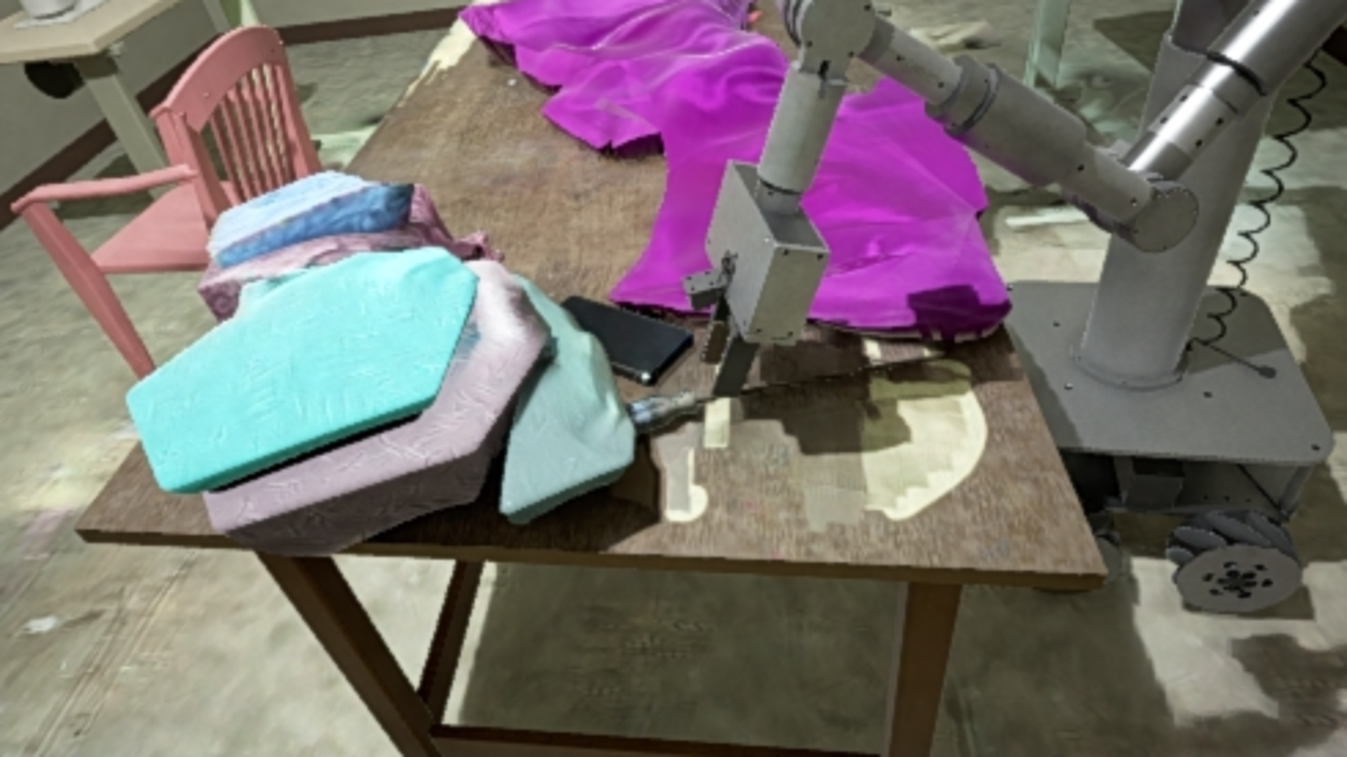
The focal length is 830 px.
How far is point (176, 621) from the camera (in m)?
1.680
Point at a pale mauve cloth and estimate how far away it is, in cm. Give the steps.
Position in the image: (360, 475)
Edge pixels: (273, 553), (543, 317)
Size in pixels = sqrt((543 - 273)^2 + (553 - 317)^2) = 359 px
Physical size ≈ 27.7 cm
Distance from the camera = focal length * physical size / size in pixels = 830 * 27.7 / 359 = 64.0 cm
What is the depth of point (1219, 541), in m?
1.320
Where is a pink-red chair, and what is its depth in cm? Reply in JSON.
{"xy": [196, 97], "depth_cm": 165.4}
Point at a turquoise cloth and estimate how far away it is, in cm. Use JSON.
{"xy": [341, 327], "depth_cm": 64.3}
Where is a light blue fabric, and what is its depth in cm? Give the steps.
Position in the image: (303, 212)
Edge pixels: (211, 235), (413, 188)
Size in pixels = sqrt((413 - 211)^2 + (235 - 188)^2) = 207 px
Physical size ≈ 20.6 cm
Distance from the camera = focal length * physical size / size in pixels = 830 * 20.6 / 207 = 82.6 cm
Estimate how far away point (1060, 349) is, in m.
1.536
